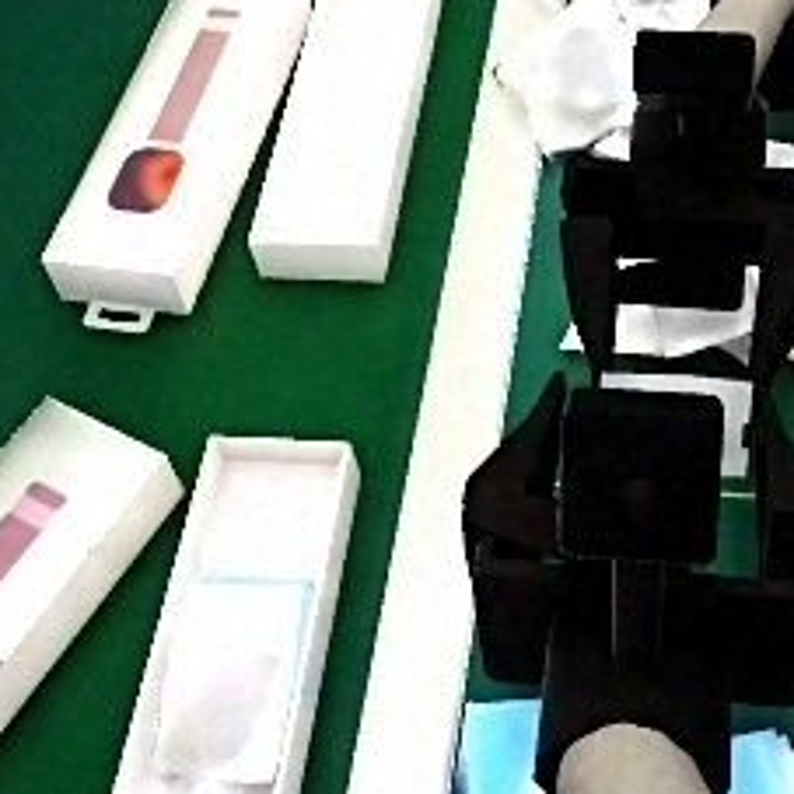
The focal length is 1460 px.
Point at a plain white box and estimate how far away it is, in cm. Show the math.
Pixel: (362, 145)
Opposite edges: (287, 102), (415, 129)
Span in pixels = √((415 - 287)² + (129 - 102)²) = 131 px
Real span ≈ 7.7 cm
Distance = focal length × real span / span in pixels = 1460 × 7.7 / 131 = 85.8 cm
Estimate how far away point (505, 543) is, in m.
0.446
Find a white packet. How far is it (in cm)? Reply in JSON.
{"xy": [571, 99], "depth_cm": 81.4}
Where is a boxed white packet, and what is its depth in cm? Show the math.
Pixel: (215, 732)
Opposite edges: (213, 779), (244, 584)
Span in pixels = √((244 - 213)² + (779 - 584)²) = 197 px
Real span ≈ 8.6 cm
Distance = focal length × real span / span in pixels = 1460 × 8.6 / 197 = 63.7 cm
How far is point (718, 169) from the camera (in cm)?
56.4
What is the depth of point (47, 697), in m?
0.654
